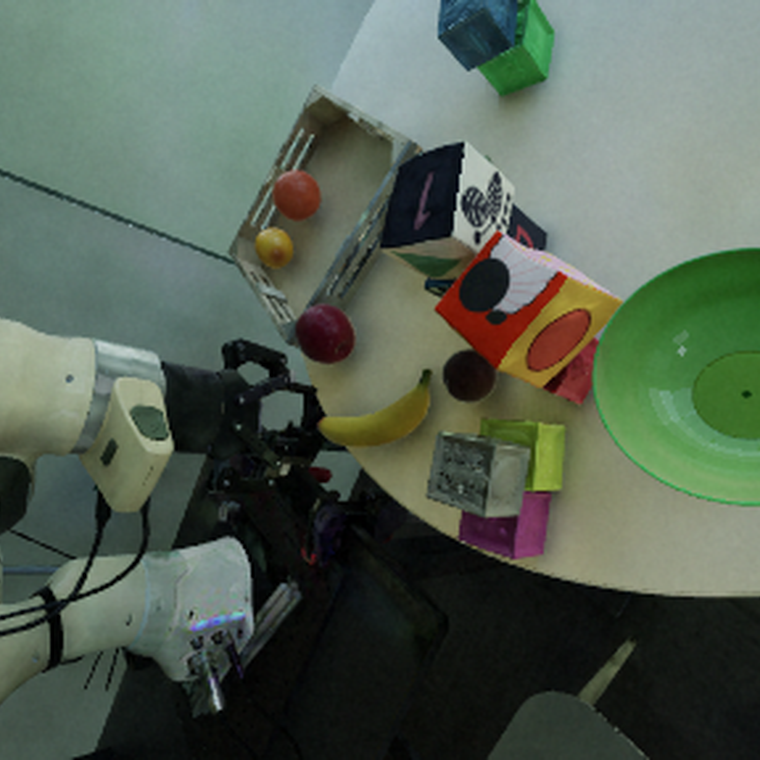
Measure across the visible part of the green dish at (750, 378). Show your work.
Physical span ≈ 15.3 cm
Edges: (758, 246), (758, 506)
Apparent span = 506 - 246 = 260 px
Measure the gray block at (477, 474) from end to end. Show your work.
Physical span ≈ 7.6 cm
Edges: (430, 466), (524, 483)
Apparent span = sqrt((524 - 430)^2 + (483 - 466)^2) = 96 px
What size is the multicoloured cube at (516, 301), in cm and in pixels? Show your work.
Physical span ≈ 10.4 cm
Edges: (469, 264), (578, 350)
Apparent span = sqrt((578 - 469)^2 + (350 - 264)^2) = 139 px
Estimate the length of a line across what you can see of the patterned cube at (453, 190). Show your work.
Physical span ≈ 11.0 cm
Edges: (431, 279), (466, 142)
Apparent span = sqrt((466 - 431)^2 + (279 - 142)^2) = 141 px
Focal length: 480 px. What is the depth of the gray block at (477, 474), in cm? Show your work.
Depth = focal length * physical span / apparent span = 480 * 7.6 / 96 = 38.0 cm
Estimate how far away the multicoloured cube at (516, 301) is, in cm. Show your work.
Depth = focal length * physical span / apparent span = 480 * 10.4 / 139 = 35.9 cm
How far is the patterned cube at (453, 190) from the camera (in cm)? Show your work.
Depth = focal length * physical span / apparent span = 480 * 11.0 / 141 = 37.4 cm
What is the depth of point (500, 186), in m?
0.387
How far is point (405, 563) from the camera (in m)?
0.913
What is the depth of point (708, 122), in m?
0.388
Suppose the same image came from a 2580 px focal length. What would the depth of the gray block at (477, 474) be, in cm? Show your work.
Depth = focal length * physical span / apparent span = 2580 * 7.6 / 96 = 204.2 cm
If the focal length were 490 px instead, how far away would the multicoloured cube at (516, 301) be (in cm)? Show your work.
Depth = focal length * physical span / apparent span = 490 * 10.4 / 139 = 36.7 cm
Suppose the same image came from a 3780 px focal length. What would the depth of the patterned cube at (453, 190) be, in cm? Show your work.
Depth = focal length * physical span / apparent span = 3780 * 11.0 / 141 = 294.9 cm
